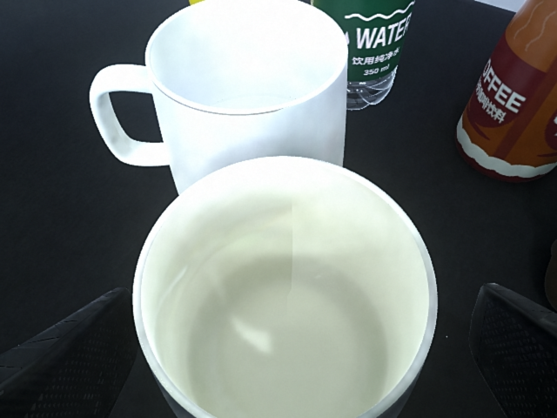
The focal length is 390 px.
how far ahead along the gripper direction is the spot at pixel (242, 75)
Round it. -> Still 5 inches.
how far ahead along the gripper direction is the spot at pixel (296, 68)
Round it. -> Still 5 inches.
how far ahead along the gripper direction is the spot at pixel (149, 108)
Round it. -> Still 7 inches.
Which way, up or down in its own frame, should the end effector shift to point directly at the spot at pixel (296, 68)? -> The gripper should go up.
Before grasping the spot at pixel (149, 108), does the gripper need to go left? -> yes
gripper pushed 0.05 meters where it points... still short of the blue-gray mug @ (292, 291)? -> yes
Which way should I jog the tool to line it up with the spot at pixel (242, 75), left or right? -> left
